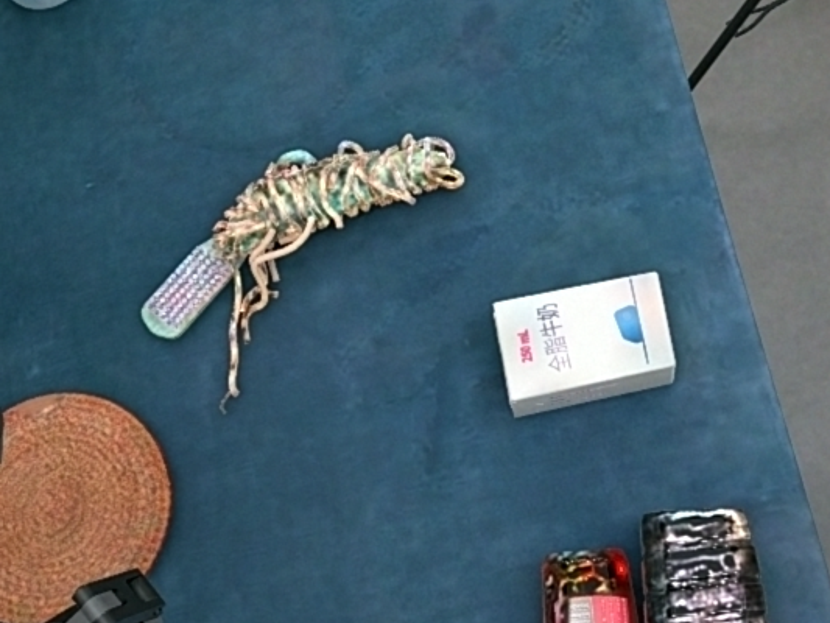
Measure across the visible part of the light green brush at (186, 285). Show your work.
Actual size: about 3.2 cm
Edge pixels: (173, 273), (207, 305)
Apparent size = sqrt((207 - 173)^2 + (305 - 273)^2) = 47 px
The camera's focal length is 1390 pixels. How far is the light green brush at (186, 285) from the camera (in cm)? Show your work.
Distance = focal length * actual size / apparent size = 1390 * 3.2 / 47 = 94.6 cm
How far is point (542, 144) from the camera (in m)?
0.969
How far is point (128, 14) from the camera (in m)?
1.033
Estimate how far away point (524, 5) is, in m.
1.009
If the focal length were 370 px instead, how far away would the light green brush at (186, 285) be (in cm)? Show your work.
Distance = focal length * actual size / apparent size = 370 * 3.2 / 47 = 25.2 cm
